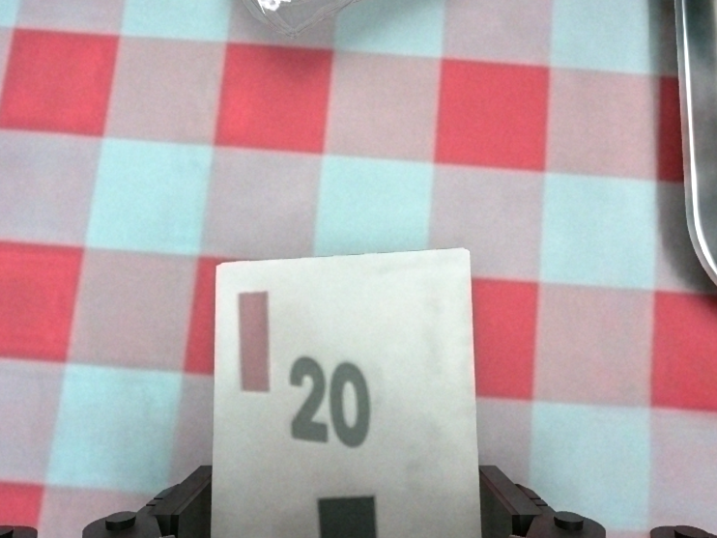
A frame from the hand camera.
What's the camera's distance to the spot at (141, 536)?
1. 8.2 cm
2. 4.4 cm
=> 1.
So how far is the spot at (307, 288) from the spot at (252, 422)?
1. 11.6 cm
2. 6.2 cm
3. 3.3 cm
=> 3.
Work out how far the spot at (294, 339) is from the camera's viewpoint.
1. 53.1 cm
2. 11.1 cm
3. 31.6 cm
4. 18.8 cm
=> 2.
